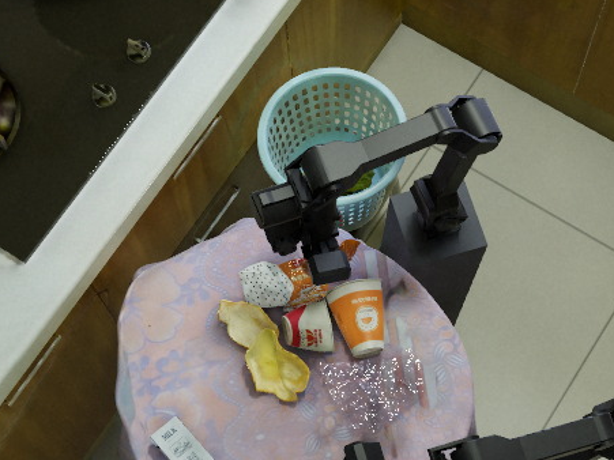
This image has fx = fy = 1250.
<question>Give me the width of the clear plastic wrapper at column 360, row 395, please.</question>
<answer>0.15 meters</answer>
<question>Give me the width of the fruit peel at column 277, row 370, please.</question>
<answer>0.11 meters</answer>
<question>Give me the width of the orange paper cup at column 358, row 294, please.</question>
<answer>0.08 meters</answer>
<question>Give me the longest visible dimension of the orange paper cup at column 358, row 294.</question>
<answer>0.13 meters</answer>
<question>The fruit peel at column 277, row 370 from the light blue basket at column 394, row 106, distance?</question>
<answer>0.58 meters</answer>
